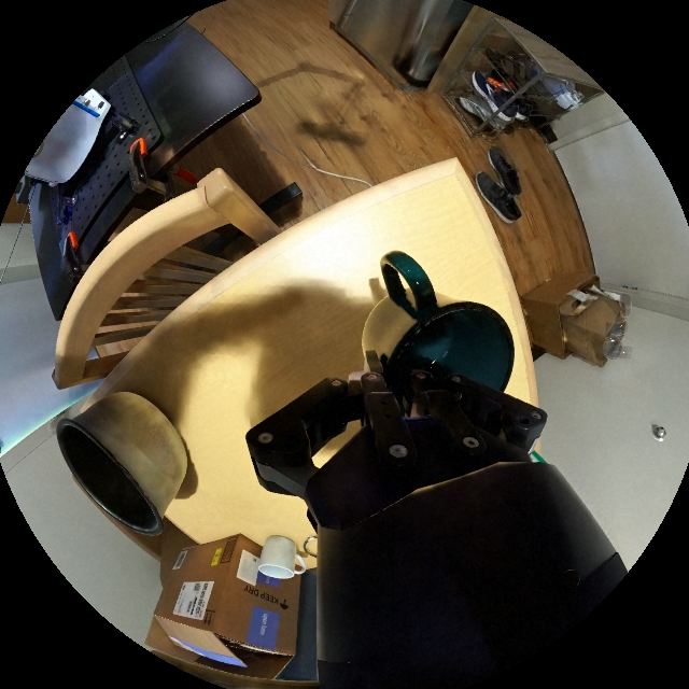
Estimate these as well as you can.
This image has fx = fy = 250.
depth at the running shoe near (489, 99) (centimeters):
58.4
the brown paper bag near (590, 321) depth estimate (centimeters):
75.1
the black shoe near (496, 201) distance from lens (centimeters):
90.3
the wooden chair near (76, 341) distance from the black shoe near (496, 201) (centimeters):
147.9
